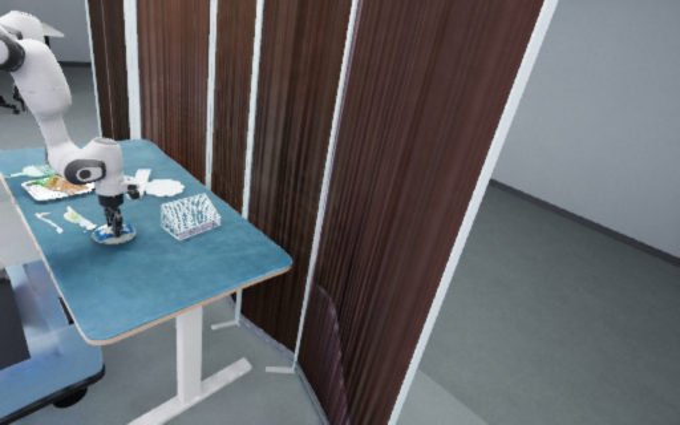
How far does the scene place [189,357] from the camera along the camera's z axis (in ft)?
5.05

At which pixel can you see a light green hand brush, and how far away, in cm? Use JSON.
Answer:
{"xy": [45, 171], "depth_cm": 171.1}

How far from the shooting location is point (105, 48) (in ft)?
7.88

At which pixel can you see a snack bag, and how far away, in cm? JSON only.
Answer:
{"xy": [72, 189], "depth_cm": 161.4}

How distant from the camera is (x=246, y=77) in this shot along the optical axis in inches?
62.92

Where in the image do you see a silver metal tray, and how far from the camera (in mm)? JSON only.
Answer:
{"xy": [39, 195], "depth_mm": 1547}

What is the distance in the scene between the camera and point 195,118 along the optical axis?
80.38 inches

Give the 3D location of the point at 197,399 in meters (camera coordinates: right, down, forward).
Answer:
(-0.607, 0.793, 1.681)

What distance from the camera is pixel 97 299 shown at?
1143 millimetres

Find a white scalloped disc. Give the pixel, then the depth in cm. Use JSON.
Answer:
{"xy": [177, 187], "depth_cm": 180.2}

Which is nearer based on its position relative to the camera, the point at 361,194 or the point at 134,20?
the point at 361,194

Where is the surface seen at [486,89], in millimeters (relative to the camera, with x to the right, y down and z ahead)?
(323, -271, 871)

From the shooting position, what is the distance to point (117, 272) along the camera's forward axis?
1.25 metres

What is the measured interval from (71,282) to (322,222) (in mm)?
830

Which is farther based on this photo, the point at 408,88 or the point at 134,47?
the point at 134,47

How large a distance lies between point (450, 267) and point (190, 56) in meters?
1.64

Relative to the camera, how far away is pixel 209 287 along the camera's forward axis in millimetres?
1270

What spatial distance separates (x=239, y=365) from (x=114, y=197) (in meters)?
0.99

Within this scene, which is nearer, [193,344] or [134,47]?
[193,344]

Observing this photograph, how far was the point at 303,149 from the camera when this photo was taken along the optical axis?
1.50 meters

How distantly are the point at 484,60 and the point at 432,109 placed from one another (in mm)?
172
